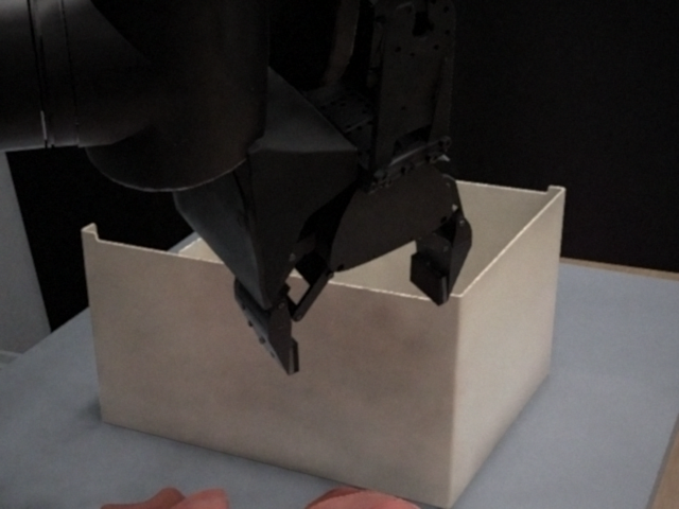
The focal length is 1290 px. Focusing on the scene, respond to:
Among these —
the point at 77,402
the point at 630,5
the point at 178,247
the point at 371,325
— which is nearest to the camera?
the point at 371,325

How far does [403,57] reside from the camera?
0.533 metres

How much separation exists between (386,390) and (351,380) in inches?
0.95

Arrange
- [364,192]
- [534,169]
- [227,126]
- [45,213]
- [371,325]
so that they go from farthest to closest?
[45,213]
[534,169]
[371,325]
[364,192]
[227,126]

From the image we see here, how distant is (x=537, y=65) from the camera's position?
187.1cm

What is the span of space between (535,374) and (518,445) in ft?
0.250

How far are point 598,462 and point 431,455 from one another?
132 mm

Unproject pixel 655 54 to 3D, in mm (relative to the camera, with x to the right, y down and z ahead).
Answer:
(448, -284, 1834)

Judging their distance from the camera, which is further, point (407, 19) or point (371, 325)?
point (371, 325)

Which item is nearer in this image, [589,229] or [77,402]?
[77,402]

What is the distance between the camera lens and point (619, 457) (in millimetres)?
872

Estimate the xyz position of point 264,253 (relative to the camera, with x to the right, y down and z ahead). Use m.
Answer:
(-0.032, 0.000, 0.561)

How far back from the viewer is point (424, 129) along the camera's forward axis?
579 millimetres

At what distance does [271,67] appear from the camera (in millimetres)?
618

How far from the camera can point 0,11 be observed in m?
0.464

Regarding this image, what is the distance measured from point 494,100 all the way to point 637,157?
0.226 meters

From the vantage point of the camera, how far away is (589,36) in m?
1.836

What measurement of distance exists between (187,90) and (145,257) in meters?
0.377

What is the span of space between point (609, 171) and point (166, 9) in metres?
1.517

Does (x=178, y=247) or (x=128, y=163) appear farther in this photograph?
(x=178, y=247)

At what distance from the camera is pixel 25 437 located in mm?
909

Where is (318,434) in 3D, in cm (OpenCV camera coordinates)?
(-1.3, 11.7, 84.0)

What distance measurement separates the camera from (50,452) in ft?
2.918
